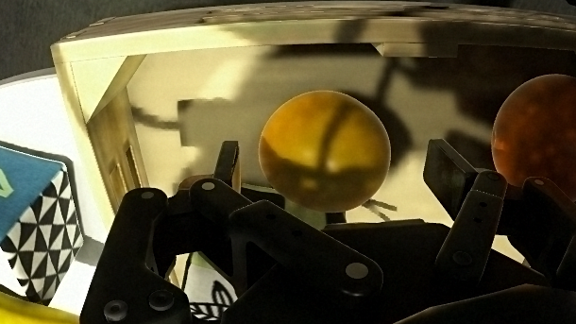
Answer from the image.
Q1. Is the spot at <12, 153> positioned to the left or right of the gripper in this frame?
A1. left

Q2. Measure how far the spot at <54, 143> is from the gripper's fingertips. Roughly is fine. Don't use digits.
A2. seven inches

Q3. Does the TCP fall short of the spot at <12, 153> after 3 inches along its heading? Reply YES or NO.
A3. NO

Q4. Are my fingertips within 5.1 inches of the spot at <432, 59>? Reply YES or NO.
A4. YES

